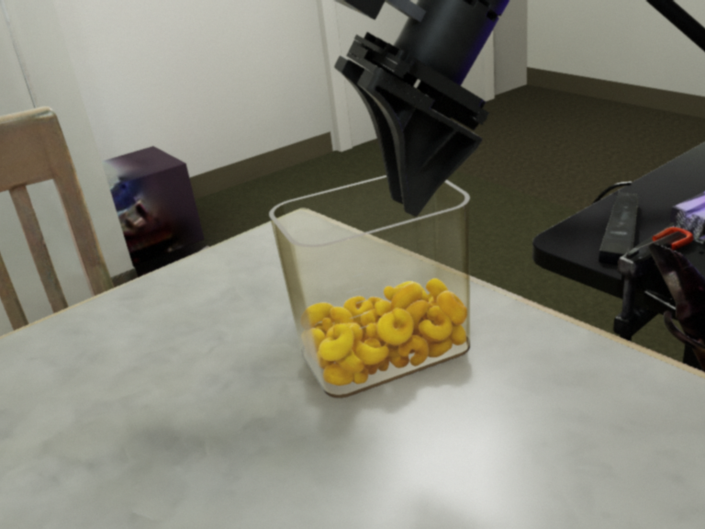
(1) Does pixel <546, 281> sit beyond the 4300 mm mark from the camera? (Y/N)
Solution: N.
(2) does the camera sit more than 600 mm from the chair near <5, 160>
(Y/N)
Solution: Y.
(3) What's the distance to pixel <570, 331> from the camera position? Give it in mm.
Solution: It's roughly 664 mm from the lens.
